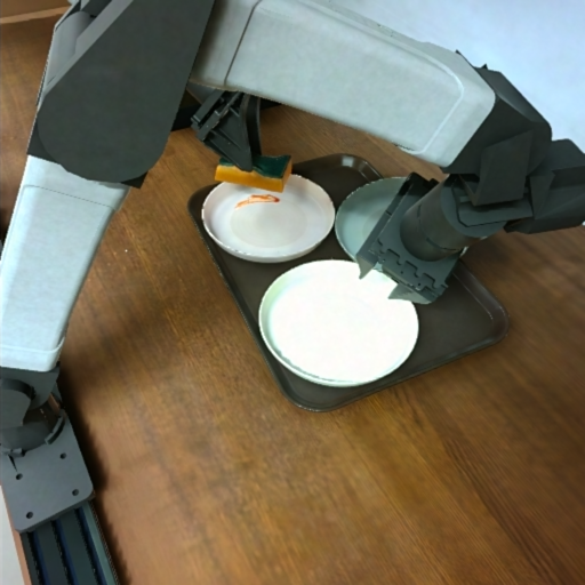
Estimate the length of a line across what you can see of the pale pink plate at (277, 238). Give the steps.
True span ≈ 18.3 cm
Edges: (205, 227), (334, 212)
Apparent span = √((334 − 205)² + (227 − 212)²) = 130 px
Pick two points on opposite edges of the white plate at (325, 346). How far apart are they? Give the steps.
True span ≈ 18.6 cm
Edges: (259, 323), (417, 323)
Apparent span = 417 − 259 = 158 px
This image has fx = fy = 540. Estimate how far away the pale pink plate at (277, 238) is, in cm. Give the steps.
Distance = focal length × true span ÷ apparent span = 540 × 18.3 ÷ 130 = 76.0 cm
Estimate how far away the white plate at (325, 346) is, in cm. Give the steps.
Distance = focal length × true span ÷ apparent span = 540 × 18.6 ÷ 158 = 63.6 cm
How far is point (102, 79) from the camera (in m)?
0.257
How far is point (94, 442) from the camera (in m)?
0.549
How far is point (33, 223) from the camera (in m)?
0.333
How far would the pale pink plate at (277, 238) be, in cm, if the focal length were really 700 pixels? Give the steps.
Distance = focal length × true span ÷ apparent span = 700 × 18.3 ÷ 130 = 98.5 cm
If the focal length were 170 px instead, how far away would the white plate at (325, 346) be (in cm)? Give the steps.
Distance = focal length × true span ÷ apparent span = 170 × 18.6 ÷ 158 = 20.0 cm
